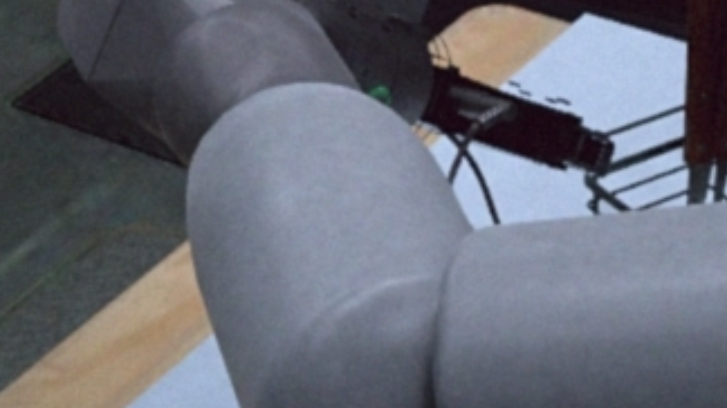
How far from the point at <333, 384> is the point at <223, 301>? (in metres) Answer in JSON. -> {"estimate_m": 0.080}
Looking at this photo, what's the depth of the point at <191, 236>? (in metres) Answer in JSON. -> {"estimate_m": 0.914}
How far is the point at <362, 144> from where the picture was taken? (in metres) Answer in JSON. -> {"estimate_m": 0.872}
